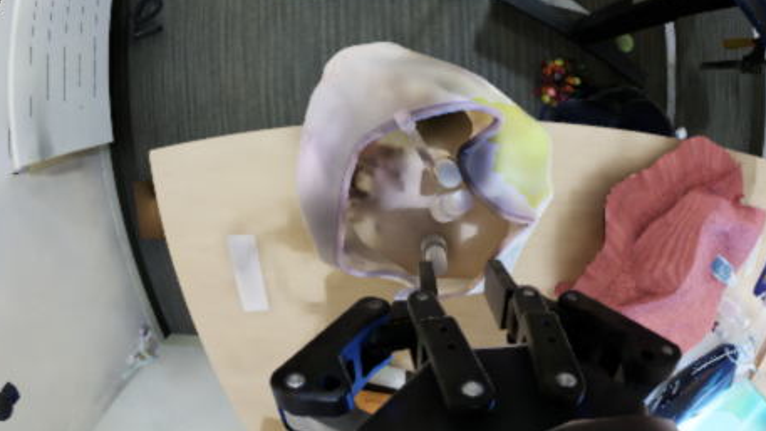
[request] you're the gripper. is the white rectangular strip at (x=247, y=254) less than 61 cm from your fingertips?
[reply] Yes
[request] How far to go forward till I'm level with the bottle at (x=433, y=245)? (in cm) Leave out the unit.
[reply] 8.0
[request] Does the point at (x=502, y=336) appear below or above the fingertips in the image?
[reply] Below
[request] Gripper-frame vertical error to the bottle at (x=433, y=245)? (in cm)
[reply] 1.2 down
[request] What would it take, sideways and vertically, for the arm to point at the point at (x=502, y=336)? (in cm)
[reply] 8.7 to the right; 15.5 down
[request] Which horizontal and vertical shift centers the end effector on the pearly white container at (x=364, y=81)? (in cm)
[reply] 5.3 to the left; 10.7 up
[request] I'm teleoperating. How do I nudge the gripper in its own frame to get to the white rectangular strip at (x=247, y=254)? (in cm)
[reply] 20.0 to the left; 4.5 down; 14.2 forward
